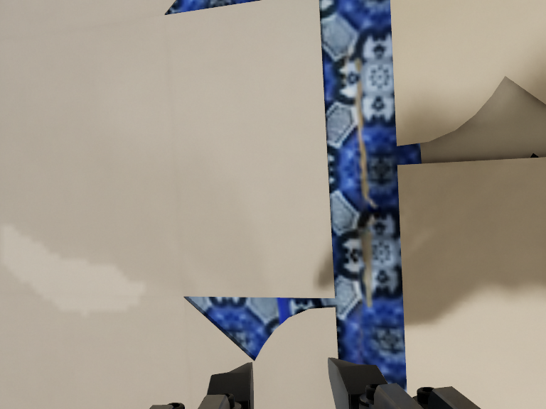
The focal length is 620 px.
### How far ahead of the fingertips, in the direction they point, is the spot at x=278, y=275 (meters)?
0.049

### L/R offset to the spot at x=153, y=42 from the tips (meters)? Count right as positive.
-0.061

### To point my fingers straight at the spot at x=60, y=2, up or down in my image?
up

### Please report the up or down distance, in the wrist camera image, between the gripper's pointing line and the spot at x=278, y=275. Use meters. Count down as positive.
-0.025

